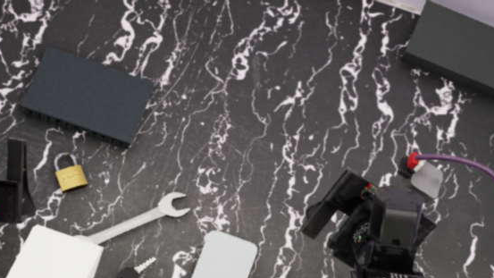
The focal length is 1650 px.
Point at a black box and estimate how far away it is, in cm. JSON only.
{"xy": [107, 93], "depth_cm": 230.8}
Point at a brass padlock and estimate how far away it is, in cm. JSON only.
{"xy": [70, 181], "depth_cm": 225.4}
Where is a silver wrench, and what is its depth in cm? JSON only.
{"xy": [163, 205], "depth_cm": 226.5}
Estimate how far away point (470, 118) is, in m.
2.399
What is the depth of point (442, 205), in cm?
233.1
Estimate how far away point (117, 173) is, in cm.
228.3
